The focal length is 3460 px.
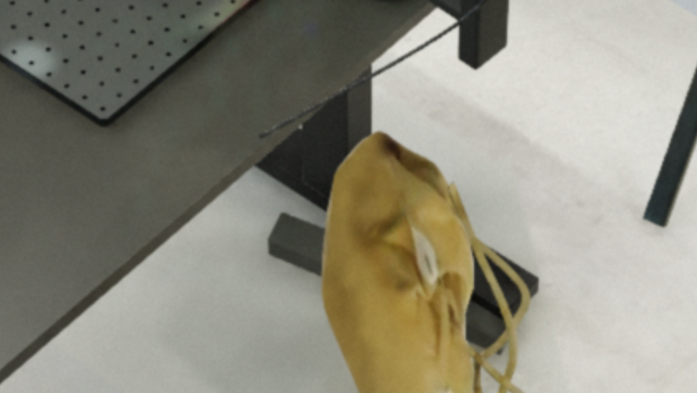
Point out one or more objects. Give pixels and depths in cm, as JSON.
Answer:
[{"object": "yellow bag", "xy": [395, 266], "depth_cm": 407.4}]

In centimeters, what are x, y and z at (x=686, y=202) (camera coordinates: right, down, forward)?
(42.9, 0.7, 440.6)

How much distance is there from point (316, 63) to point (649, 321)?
0.851 m

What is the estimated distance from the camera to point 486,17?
359.9 centimetres

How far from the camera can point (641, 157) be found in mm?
4458

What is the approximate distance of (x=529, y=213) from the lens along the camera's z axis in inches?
173.00

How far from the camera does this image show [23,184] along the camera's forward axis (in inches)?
136.96

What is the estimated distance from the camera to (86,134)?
3.523 metres

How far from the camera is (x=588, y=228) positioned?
437.7 centimetres

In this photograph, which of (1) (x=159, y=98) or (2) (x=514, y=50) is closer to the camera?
(1) (x=159, y=98)

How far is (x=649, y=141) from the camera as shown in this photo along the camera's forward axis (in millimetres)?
4477

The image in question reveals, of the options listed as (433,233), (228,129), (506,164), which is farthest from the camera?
(506,164)

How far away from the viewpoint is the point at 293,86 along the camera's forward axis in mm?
3565

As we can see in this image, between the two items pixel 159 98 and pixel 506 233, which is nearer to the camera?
pixel 159 98

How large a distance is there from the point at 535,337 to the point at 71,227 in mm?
972

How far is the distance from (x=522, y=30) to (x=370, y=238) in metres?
0.635

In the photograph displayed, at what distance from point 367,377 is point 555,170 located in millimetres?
527

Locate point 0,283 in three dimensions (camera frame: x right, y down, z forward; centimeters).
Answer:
(-34.1, 8.5, 339.3)
